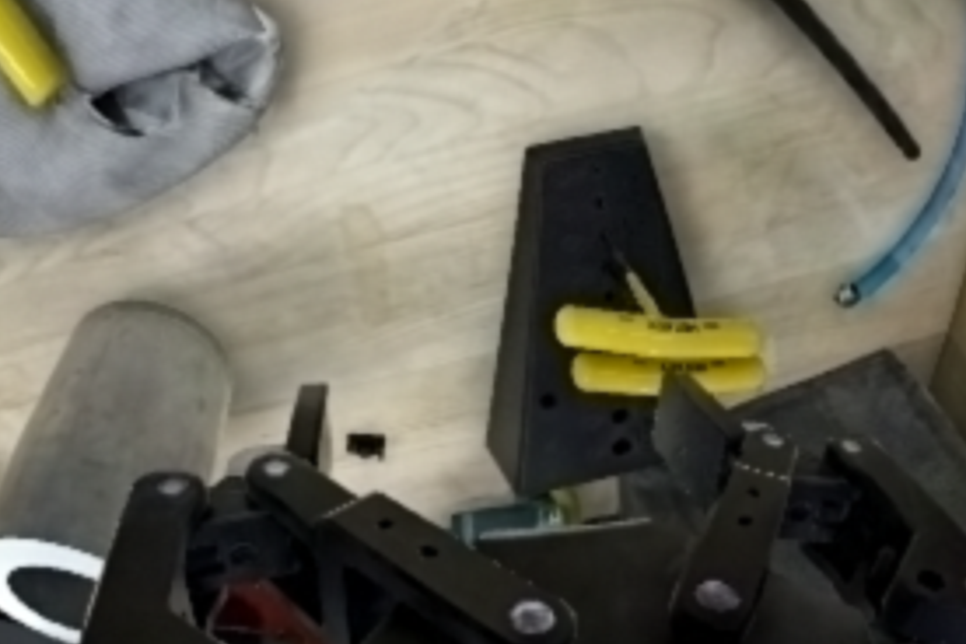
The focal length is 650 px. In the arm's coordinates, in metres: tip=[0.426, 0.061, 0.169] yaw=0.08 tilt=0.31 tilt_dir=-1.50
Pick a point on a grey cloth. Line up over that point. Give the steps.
Grey cloth: at (148, 113)
Where the gripper would land: (441, 166)
Offset right in the image ≈ -0.123 m
Offset up in the image ≈ 0.039 m
Image right, in the arm's axes = (cos(yaw), sin(yaw)) = (cos(0.08), sin(0.08)) = (0.997, 0.080)
Image up, in the arm's axes = (-sin(yaw), cos(yaw)) = (-0.080, 0.997)
Move = offset right × image right + offset up × image up = -0.123 × (0.997, 0.080) + 0.039 × (-0.080, 0.997) = (-0.126, 0.029) m
Goal = tip + move = (0.426, 0.061) + (-0.126, 0.029) = (0.300, 0.090) m
Distance to move = √((-0.126)² + 0.029²) = 0.129 m
Lined up before moving (within 0.02 m)? 0.129 ≥ 0.02, so no
